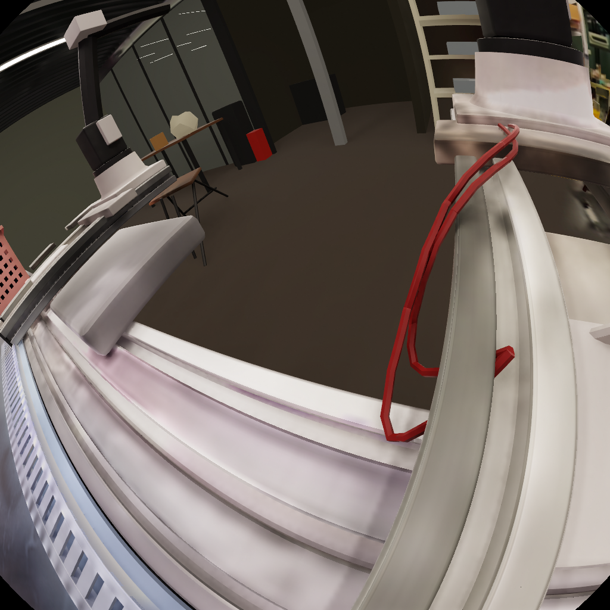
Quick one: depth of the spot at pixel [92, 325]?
12.4 centimetres
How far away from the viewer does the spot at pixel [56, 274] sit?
25.9 centimetres
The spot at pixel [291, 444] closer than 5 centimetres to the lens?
No
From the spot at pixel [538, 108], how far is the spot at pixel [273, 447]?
20.8 centimetres
